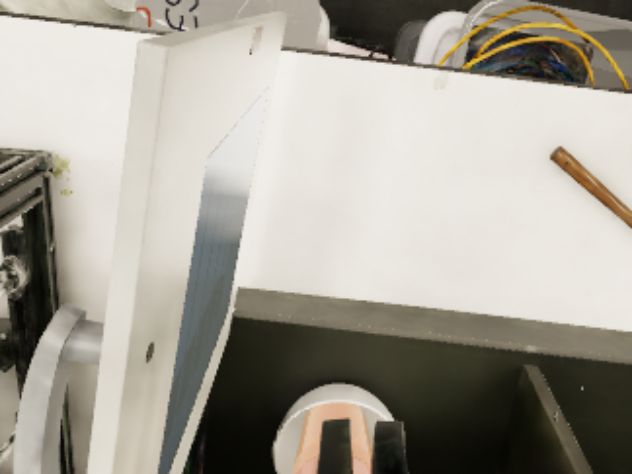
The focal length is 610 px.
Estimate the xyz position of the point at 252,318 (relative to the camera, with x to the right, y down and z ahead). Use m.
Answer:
(-0.055, 0.072, 0.564)

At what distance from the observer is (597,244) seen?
1.992 feet

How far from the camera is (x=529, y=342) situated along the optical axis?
59.9cm

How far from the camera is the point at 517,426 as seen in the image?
0.57 m

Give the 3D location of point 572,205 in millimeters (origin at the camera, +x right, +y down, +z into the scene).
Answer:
(260, -32, 592)

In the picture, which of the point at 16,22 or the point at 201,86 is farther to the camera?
the point at 16,22

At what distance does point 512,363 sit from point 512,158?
196 mm

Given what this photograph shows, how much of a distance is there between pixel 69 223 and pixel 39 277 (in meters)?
0.06

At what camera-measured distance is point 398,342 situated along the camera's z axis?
56.8cm

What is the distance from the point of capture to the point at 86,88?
22.40 inches

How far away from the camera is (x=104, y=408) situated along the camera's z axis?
0.620 ft

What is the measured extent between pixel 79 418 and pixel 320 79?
45.9cm

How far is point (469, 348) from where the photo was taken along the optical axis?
56.8 cm

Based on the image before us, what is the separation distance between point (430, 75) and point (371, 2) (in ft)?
2.88

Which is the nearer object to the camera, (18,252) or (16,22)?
(16,22)

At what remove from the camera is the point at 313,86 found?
558mm
